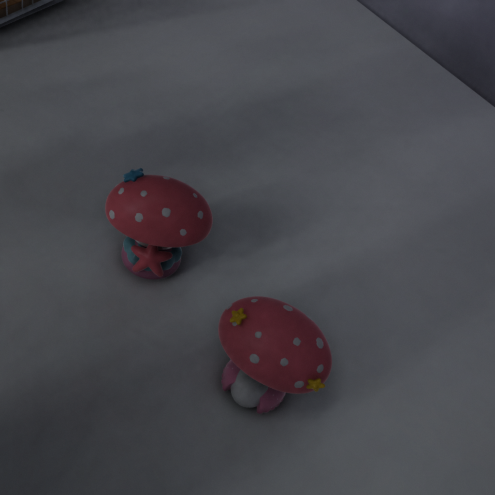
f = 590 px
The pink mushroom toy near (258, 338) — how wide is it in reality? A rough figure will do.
2 in
